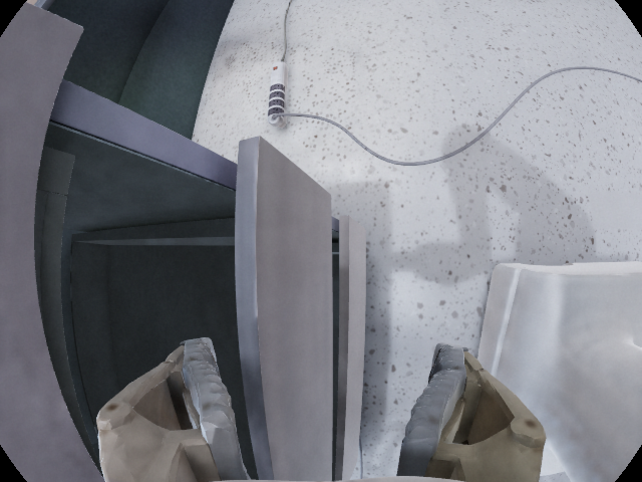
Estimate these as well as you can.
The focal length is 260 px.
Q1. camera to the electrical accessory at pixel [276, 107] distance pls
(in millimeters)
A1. Depth: 715 millimeters.

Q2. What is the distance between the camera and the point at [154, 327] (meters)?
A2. Roughly 0.391 meters.

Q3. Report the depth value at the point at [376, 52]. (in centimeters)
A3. Roughly 65.3 centimeters from the viewpoint.

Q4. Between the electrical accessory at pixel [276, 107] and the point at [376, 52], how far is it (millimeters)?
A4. Roughly 361 millimeters.

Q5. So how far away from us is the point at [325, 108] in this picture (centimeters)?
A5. The point at [325, 108] sits about 69.4 centimeters away.

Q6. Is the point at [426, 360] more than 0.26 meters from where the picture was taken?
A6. Yes.

